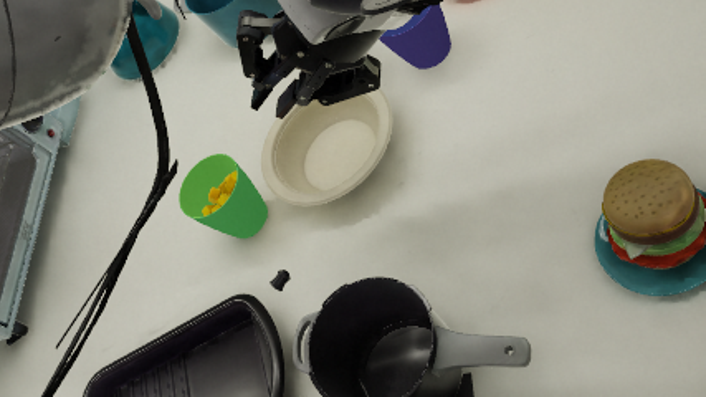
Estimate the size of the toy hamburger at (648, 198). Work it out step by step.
Real size ≈ 6.2 cm
Edges: (648, 158), (648, 234)
Apparent size = 234 - 158 = 76 px
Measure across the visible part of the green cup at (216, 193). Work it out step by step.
Real size ≈ 10.1 cm
Edges: (191, 168), (256, 234)
Apparent size = √((256 - 191)² + (234 - 168)²) = 93 px
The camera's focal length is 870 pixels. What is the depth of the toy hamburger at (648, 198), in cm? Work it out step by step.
Depth = focal length · real size / apparent size = 870 · 6.2 / 76 = 71.0 cm
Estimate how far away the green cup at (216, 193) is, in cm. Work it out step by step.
Depth = focal length · real size / apparent size = 870 · 10.1 / 93 = 94.5 cm
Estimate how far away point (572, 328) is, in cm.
71.7
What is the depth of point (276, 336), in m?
0.838
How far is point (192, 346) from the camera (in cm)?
92.1
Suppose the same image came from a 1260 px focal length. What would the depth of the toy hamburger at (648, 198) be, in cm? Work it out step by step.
Depth = focal length · real size / apparent size = 1260 · 6.2 / 76 = 102.8 cm
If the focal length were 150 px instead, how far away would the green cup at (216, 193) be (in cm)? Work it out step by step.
Depth = focal length · real size / apparent size = 150 · 10.1 / 93 = 16.3 cm
